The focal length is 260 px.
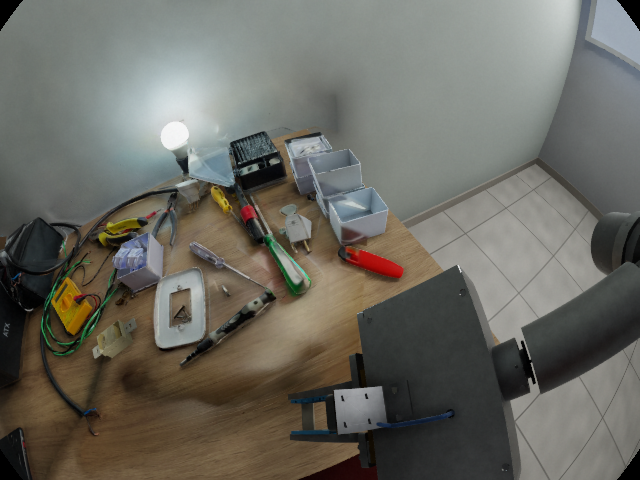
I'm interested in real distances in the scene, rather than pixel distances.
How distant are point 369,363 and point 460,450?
0.085 metres

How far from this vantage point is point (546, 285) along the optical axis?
1.045 meters

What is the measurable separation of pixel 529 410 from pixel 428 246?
0.966 m

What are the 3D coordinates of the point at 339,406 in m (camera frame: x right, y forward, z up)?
(0.011, 0.128, -0.094)

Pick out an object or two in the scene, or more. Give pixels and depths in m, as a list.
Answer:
- yellow multimeter (64, 309): 0.329 m
- white light bulb (177, 142): 0.458 m
- red utility knife (383, 263): 0.364 m
- white wall plate (177, 338): 0.321 m
- white box (327, 178): 0.373 m

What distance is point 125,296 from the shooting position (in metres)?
0.367

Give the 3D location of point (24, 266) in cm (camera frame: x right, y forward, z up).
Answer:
(-66.9, 31.9, -6.0)

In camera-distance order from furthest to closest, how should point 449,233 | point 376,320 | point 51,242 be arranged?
point 449,233
point 51,242
point 376,320

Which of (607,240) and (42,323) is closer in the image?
(607,240)

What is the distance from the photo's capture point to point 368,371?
0.160m

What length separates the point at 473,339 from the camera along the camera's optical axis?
0.398ft

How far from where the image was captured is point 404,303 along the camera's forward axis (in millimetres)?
165

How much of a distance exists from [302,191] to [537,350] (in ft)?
1.435

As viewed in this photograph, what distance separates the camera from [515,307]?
1.008 metres

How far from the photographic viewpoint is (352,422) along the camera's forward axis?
0.124 meters

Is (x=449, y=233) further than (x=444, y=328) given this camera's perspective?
Yes

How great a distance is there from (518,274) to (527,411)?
0.708 m

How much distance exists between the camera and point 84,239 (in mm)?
460
